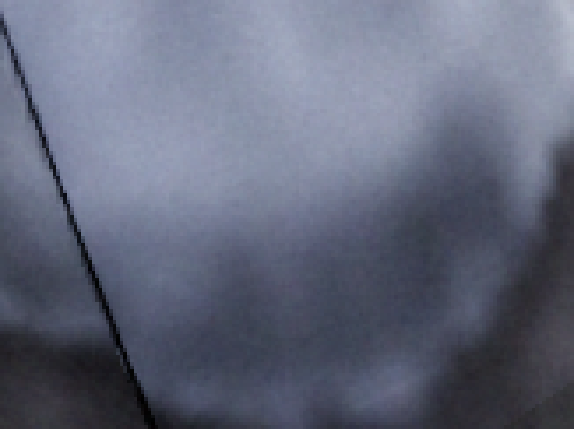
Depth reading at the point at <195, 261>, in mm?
107 mm.
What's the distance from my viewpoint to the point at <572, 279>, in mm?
101 mm.
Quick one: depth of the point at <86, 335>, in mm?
109 mm.
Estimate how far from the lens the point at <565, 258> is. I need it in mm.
101 mm.
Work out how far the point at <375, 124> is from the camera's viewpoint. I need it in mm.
103 mm.
